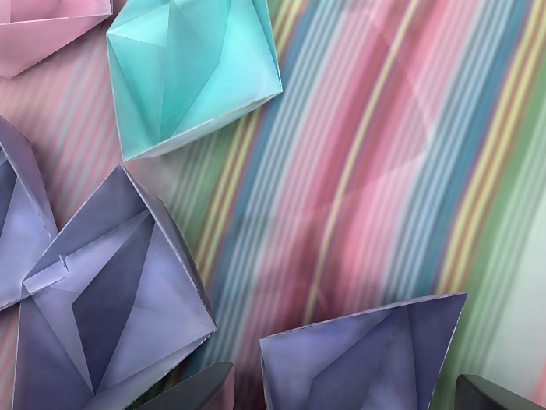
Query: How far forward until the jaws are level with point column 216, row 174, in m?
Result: 0.023 metres forward.
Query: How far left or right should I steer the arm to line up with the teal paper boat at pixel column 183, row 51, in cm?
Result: Should be 3.9 centimetres left.
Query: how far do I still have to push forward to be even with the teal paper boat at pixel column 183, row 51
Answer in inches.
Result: Approx. 0.6 inches.
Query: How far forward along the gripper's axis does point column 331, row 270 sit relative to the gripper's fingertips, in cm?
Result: 1.7 centimetres from the fingertips.
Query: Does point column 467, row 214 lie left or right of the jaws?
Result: Right!
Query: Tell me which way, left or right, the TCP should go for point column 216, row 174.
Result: For point column 216, row 174, it's left.
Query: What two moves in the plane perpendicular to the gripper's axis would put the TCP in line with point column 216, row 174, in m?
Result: Shift 0.033 metres left and 0.049 metres up.
